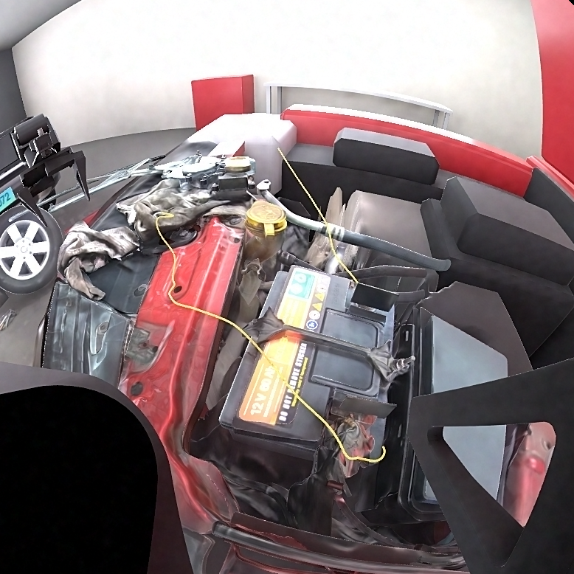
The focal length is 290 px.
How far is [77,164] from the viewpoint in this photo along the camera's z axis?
1.232 feet

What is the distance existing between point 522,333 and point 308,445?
705mm

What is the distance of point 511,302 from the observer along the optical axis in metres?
0.555

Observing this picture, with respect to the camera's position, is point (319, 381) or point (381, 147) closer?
point (319, 381)

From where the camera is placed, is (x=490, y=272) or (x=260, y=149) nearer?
(x=490, y=272)

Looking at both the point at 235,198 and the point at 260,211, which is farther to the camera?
the point at 235,198

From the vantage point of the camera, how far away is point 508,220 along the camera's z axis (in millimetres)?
505

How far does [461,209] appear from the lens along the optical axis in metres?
0.560

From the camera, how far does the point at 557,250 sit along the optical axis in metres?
0.471

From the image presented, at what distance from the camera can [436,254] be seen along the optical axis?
59.5cm

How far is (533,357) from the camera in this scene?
0.682 metres

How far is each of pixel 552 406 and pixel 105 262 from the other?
1.542 ft

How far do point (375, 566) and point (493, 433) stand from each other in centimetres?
18.1

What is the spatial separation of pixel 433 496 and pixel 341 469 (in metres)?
0.089

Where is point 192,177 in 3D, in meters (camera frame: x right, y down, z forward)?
(-0.163, -0.194, 0.470)

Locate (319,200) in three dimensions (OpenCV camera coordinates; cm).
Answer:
(10.5, -27.8, 90.7)

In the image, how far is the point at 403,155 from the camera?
2.425 ft
